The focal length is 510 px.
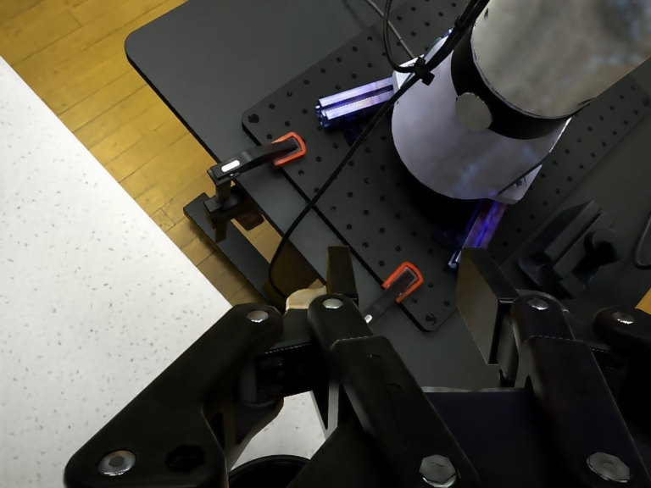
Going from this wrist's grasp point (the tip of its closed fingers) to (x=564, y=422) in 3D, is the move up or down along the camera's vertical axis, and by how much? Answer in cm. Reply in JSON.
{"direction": "down", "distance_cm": 1.9}

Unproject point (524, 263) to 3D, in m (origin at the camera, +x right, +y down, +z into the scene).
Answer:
(0.219, 0.021, 0.563)

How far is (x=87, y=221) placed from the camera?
41.4 cm

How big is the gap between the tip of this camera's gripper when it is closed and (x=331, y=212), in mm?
361

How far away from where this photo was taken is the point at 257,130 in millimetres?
537

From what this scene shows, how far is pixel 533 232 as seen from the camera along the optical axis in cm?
59.4

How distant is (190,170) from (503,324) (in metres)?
1.291

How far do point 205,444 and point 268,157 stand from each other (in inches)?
17.46

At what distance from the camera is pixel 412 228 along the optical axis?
54.7 cm

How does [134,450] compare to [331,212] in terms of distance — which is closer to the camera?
[134,450]

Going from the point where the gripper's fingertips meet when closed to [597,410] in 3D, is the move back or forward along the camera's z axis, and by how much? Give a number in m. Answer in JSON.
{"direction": "back", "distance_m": 0.088}

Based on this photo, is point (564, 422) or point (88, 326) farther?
point (88, 326)

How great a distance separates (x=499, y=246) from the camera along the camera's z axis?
565mm

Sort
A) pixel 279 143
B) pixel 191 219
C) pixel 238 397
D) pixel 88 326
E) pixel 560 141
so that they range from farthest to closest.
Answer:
pixel 191 219, pixel 560 141, pixel 279 143, pixel 88 326, pixel 238 397

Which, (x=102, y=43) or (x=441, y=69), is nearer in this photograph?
(x=441, y=69)

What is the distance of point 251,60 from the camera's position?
57.1cm

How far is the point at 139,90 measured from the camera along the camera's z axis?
137.0 cm

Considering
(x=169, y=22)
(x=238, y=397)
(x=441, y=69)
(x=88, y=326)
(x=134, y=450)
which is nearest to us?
(x=134, y=450)

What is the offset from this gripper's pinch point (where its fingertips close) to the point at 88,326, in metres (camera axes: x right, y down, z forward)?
(-0.208, 0.054, 0.221)

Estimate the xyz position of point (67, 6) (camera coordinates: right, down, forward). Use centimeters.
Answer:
(-70.0, -64.5, 138.6)

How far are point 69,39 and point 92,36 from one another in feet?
0.191

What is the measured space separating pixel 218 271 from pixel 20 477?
93.9cm

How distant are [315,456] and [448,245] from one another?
0.479m

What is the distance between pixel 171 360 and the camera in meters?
0.400

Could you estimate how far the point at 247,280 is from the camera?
1.229 m

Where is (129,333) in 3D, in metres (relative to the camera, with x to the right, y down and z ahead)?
(-0.153, 0.070, 0.399)
